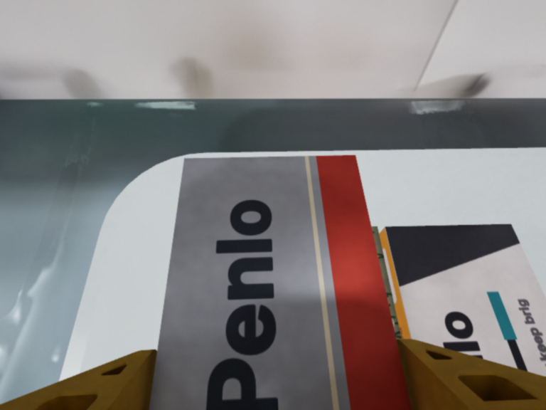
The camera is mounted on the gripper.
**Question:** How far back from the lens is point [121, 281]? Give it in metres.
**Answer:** ~0.121 metres.

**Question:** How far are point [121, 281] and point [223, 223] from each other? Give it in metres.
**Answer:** ~0.056 metres.

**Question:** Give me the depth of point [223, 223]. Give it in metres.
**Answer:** ~0.101 metres.

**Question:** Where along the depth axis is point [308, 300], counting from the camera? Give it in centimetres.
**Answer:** ~8.9 centimetres.

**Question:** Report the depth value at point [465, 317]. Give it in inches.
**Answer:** ~5.6 inches.

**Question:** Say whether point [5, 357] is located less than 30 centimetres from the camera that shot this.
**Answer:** Yes.

